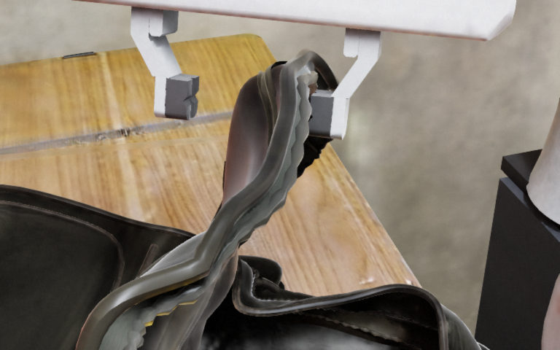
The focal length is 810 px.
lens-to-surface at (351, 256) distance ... 0.721 m
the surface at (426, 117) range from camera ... 1.292 m
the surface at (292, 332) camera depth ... 0.579 m
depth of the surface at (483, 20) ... 0.302 m
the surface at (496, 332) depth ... 0.889 m
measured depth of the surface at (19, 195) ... 0.486 m
